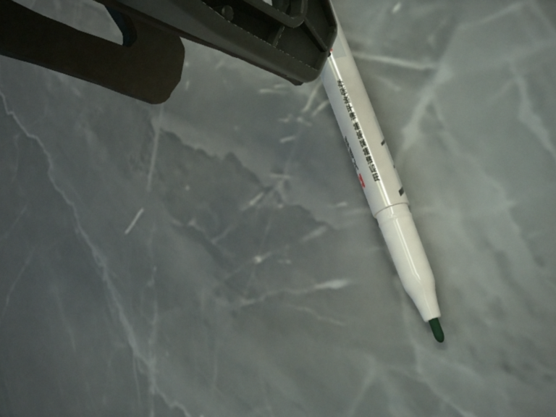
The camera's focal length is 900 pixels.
Where along the depth axis is the spot at pixel (317, 256), counting from the camera? Reply in plain English.
253 millimeters.
Next: the spot at pixel (379, 127) or the spot at pixel (182, 234), which is closer to the camera? Reply in plain English.
Pretty sure it's the spot at pixel (379, 127).
Does the white pen at (386, 211) fall at a range of less than 400 millimeters from the camera? Yes or no?
yes
what is distance of the spot at pixel (15, 232) to the camera
Reply in plain English.
Depth: 350 millimeters.
